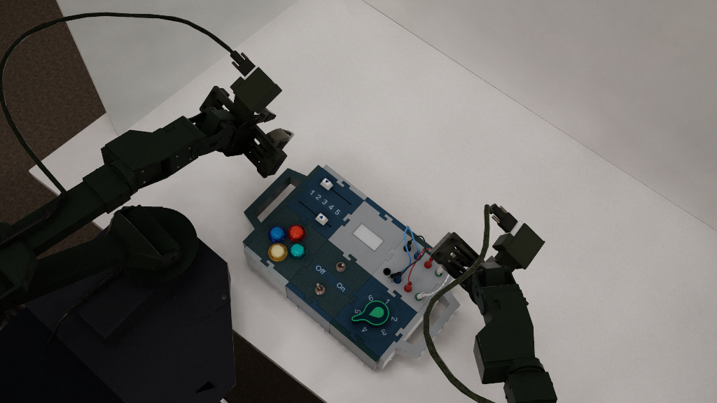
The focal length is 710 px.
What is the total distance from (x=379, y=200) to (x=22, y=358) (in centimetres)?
66.9

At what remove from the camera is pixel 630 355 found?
1.270 meters

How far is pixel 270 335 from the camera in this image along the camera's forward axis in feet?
4.129

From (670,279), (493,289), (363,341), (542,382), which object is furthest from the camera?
(670,279)

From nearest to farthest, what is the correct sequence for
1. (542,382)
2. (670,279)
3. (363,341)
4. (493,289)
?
(542,382), (493,289), (363,341), (670,279)

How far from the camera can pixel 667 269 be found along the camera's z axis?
4.398 ft

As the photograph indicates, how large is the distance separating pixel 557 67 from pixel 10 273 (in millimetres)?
997

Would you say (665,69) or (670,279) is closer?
(665,69)

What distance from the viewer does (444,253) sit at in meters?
0.957

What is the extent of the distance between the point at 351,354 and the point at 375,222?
0.235m

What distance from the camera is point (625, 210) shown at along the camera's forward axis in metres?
1.386

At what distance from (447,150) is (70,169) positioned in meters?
0.735

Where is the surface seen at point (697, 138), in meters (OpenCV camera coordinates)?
(0.596, -0.110, 1.256)

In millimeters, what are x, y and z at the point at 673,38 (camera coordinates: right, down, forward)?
(505, -262, 1145)

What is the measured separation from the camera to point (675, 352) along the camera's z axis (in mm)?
1276

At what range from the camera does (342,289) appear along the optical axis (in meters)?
1.214

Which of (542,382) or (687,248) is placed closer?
(542,382)

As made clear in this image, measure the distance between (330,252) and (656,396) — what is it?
620 mm

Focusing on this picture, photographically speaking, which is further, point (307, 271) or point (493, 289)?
point (307, 271)

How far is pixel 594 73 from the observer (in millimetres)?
1295

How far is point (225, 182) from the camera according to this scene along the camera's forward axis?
4.509 feet

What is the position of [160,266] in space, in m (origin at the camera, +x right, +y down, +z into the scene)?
(-0.286, 0.094, 1.032)

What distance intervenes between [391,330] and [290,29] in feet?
2.306
